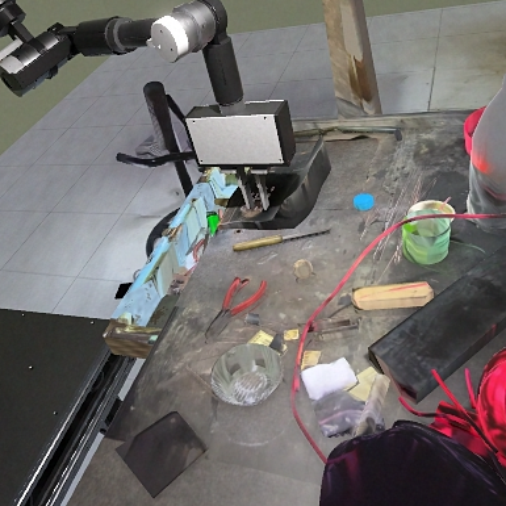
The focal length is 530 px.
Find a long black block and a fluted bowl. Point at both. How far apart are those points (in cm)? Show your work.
Long black block: pixel (464, 320), depth ≈ 61.5 cm
Fluted bowl: pixel (259, 372), depth ≈ 65.4 cm
Offset in the image plane ≈ 24.6 cm
Depth offset = 65.4 − 61.5 = 3.9 cm
Straight-line distance = √(offset in the image plane² + depth offset²) = √(24.6² + 3.9²) = 24.9 cm
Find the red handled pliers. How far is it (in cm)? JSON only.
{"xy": [220, 318], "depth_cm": 73.4}
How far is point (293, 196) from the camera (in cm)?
83.1
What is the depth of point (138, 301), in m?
0.861
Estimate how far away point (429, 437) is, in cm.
51.6
